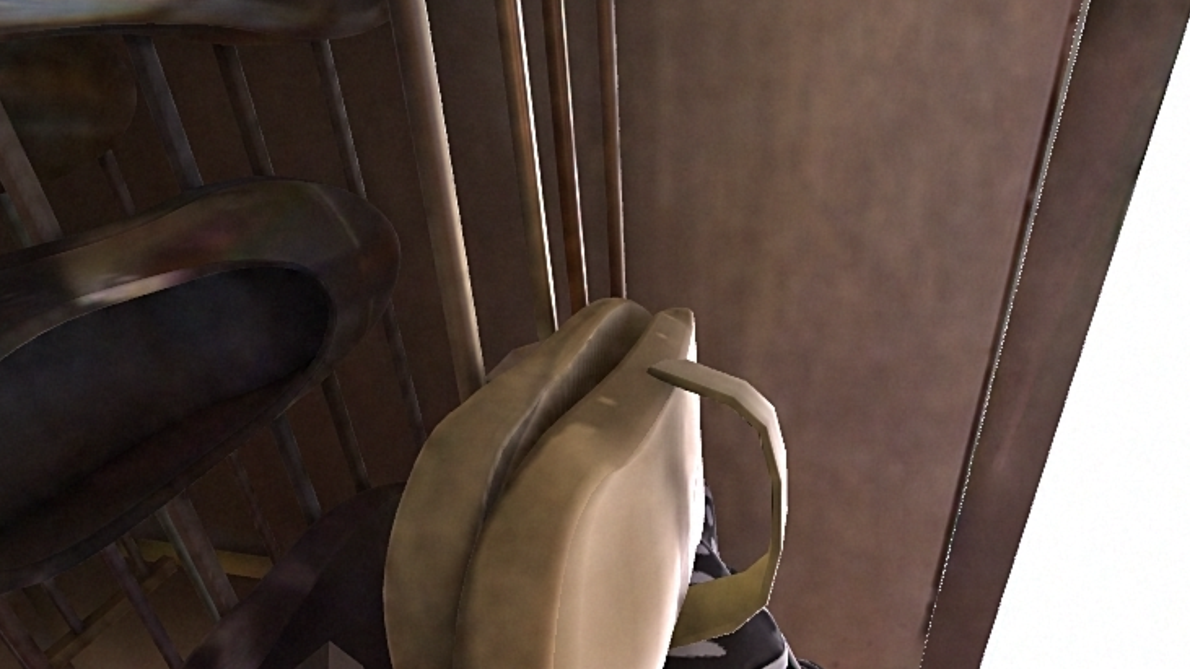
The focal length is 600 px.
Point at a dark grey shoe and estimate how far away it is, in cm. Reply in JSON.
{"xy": [144, 368], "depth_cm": 21.7}
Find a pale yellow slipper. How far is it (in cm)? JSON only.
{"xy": [549, 661], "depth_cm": 9.4}
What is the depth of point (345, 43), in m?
0.351
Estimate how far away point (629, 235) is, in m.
0.365
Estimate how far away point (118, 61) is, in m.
0.334
